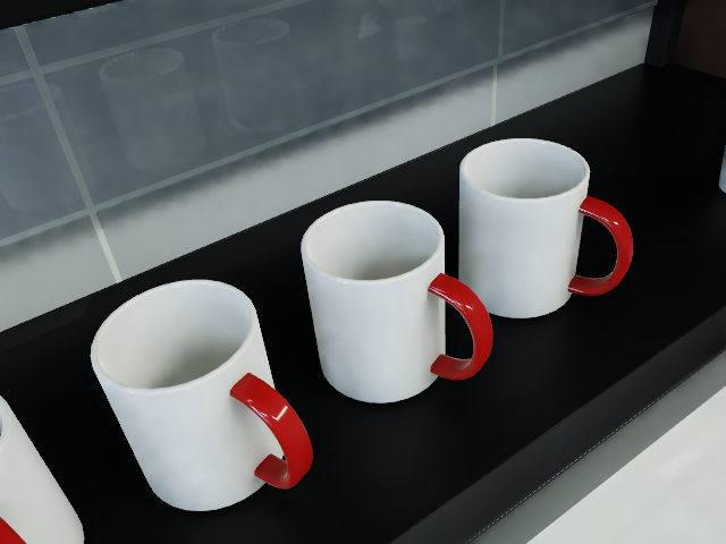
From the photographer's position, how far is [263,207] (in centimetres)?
57.0

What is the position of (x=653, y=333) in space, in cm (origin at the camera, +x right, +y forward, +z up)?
(19.1, 43.2, -4.1)

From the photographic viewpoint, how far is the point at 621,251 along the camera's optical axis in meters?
0.407

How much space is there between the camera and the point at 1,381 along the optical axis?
446 millimetres

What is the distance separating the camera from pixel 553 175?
1.500ft

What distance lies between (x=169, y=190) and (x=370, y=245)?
184 mm

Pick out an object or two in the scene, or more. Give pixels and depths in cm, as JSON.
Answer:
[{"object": "white mug", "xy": [512, 211], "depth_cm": 39.9}]

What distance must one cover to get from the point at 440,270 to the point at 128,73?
0.839ft

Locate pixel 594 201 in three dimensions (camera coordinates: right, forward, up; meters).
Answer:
(0.144, 0.410, 0.044)

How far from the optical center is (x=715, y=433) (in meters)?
1.135

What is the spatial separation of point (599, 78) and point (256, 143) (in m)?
0.435

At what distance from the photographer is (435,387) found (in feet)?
1.348

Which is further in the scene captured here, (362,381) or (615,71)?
(615,71)

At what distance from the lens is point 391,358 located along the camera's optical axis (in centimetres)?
37.8

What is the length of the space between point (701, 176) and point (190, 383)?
48.6cm

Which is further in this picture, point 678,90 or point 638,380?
point 678,90

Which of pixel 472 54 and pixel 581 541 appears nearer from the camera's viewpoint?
pixel 472 54

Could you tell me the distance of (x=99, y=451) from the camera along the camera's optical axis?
39.2 cm
